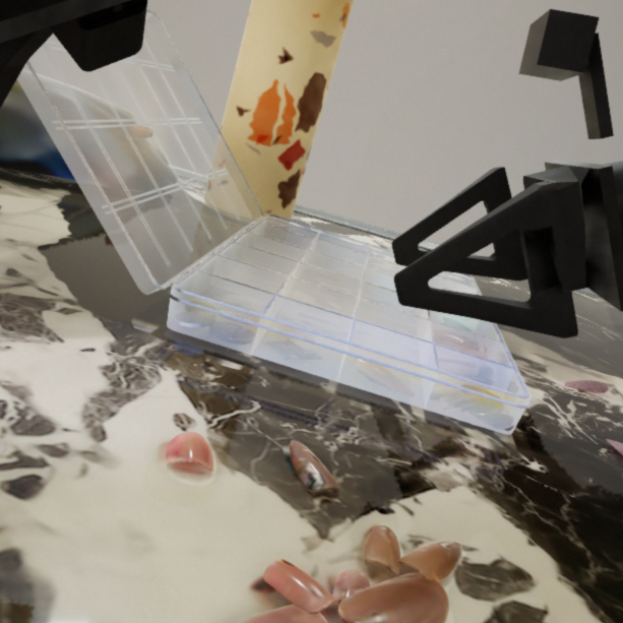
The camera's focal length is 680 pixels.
From the lens, the point at column 313, row 24 is about 0.43 m away.
Between the point at column 560, row 263 and the point at column 21, row 21, the greater distance from the camera belongs to the point at column 560, row 263.
From the camera, the point at column 511, row 362 is more distant than the point at column 142, row 11 by 0.11 m.
The distance separating the point at column 313, row 24 and the point at column 511, row 362 is roughly 0.27 m.
The point at column 7, row 29 has a depth from the camera of 0.14 m.
